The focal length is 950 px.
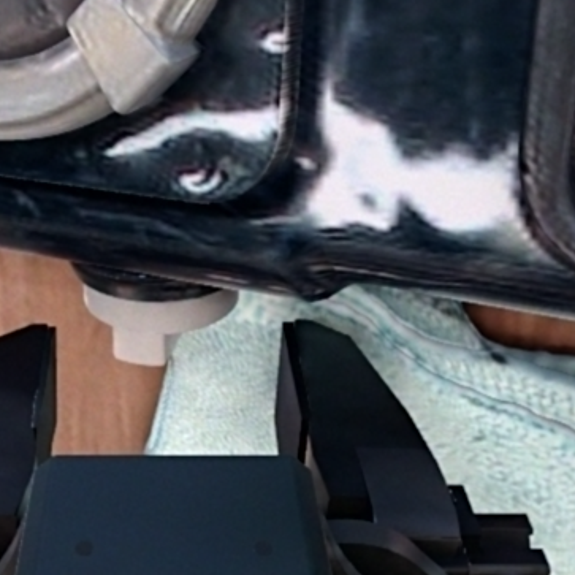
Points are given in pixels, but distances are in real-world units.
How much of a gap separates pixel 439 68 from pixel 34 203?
63mm

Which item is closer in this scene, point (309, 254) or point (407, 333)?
point (309, 254)

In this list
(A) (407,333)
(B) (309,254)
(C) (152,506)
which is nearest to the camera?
(C) (152,506)

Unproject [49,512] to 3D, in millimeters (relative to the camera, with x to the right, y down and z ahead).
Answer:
(-23, 21, 91)

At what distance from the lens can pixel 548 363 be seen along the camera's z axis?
170 mm

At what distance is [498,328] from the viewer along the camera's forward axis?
174 millimetres

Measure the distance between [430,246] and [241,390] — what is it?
2.89 inches

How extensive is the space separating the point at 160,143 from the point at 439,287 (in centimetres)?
4.1

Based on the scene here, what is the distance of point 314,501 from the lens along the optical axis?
0.098 m

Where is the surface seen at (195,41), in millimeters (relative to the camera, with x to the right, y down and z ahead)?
(-11, -30, 115)

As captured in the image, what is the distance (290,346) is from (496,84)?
6.7 cm

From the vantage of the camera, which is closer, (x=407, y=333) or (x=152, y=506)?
(x=152, y=506)

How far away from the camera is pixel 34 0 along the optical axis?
0.118 metres

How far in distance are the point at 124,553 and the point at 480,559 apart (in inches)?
2.48

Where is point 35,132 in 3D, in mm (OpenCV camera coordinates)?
(-33, -20, 121)

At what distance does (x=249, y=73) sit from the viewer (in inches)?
4.55

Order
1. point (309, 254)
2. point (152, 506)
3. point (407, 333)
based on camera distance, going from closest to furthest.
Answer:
point (152, 506) < point (309, 254) < point (407, 333)

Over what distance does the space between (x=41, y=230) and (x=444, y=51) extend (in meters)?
0.065

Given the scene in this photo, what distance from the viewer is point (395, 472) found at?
0.134 meters

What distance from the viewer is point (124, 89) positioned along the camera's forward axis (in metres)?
0.110

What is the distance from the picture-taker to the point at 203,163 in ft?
0.404

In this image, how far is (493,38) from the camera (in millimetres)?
109
